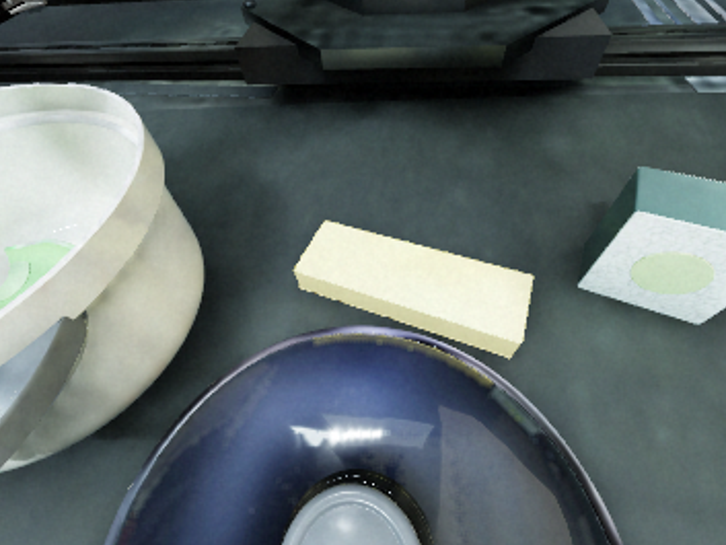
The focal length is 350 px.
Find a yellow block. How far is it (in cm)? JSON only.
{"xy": [437, 303], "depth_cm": 11.0}
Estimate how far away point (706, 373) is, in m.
0.104
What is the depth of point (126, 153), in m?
0.126
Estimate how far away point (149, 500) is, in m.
0.085
